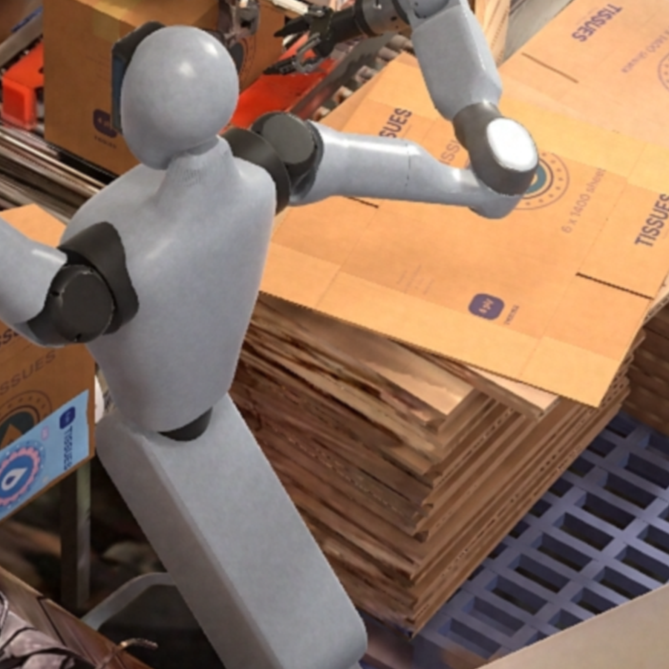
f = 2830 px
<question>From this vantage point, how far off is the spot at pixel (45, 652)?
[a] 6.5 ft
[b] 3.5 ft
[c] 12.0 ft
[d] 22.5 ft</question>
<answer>[c]</answer>
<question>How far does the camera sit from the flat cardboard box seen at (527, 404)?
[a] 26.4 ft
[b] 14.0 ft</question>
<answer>[b]</answer>
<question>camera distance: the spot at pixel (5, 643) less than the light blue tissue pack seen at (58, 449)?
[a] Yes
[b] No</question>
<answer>[a]</answer>
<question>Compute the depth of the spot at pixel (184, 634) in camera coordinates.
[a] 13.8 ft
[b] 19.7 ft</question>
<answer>[a]</answer>
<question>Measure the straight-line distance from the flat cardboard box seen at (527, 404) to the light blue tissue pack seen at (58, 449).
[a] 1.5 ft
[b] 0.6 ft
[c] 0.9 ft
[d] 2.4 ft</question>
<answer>[d]</answer>
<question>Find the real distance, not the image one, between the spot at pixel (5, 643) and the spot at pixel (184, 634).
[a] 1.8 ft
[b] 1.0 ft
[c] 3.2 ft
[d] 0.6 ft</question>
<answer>[a]</answer>
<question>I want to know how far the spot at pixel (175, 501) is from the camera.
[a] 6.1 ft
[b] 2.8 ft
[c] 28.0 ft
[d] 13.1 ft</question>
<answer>[d]</answer>
